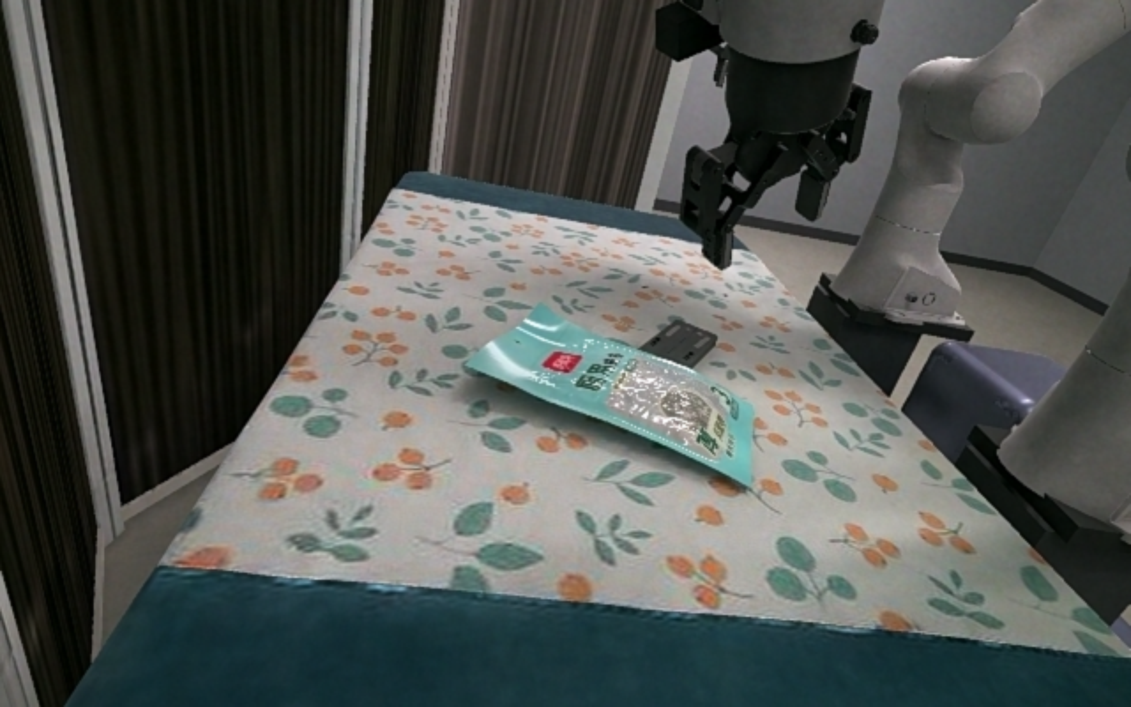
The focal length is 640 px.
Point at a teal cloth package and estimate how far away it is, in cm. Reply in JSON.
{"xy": [596, 379], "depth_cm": 63.6}
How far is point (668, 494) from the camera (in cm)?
54.8
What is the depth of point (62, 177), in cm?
94.9
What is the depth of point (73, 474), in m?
0.999
